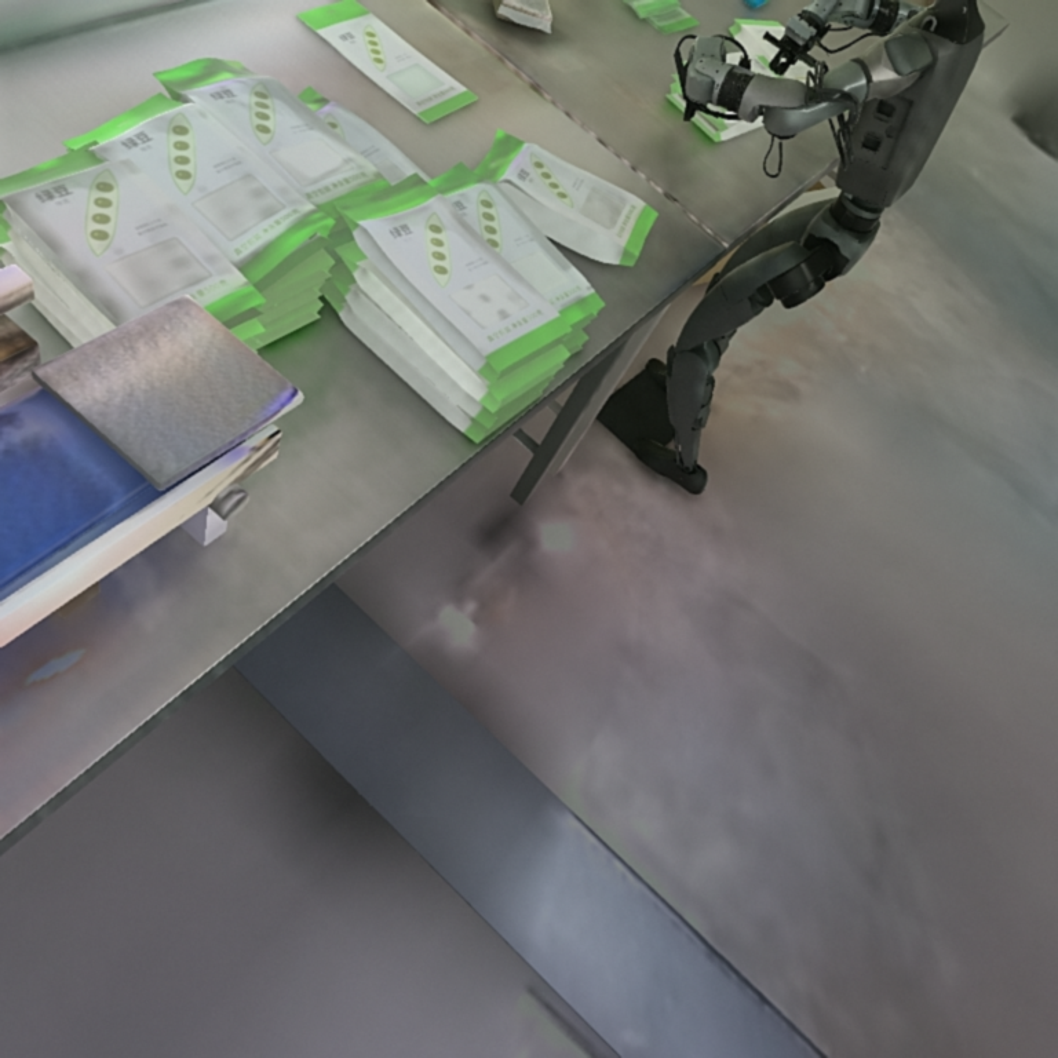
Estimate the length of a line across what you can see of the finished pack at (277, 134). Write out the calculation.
Actual span ≈ 25.8 cm
Edge pixels: (191, 61), (351, 198)
Apparent span = √((351 − 191)² + (198 − 61)²) = 211 px
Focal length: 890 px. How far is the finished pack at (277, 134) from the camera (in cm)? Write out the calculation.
Distance from the camera = focal length × actual span ÷ apparent span = 890 × 25.8 ÷ 211 = 108.8 cm
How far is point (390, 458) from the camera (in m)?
1.006
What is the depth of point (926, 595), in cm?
233.7
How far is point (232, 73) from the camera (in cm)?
106.0
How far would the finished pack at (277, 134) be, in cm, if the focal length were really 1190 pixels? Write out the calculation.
Distance from the camera = focal length × actual span ÷ apparent span = 1190 × 25.8 ÷ 211 = 145.5 cm
